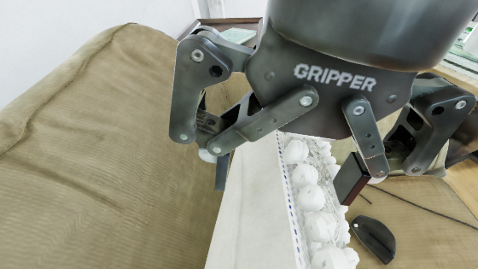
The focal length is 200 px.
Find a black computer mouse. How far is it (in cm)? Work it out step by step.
Location: (375, 234)
Edges: (365, 247), (386, 226)
Size in the image = sqrt((386 - 365)^2 + (247 - 226)^2) = 30 px
Actual size: about 6.9 cm
Depth = focal length * actual size / size in the image = 200 * 6.9 / 30 = 46.0 cm
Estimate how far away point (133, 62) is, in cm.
36.6
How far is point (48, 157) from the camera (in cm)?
22.4
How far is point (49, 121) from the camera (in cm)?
25.5
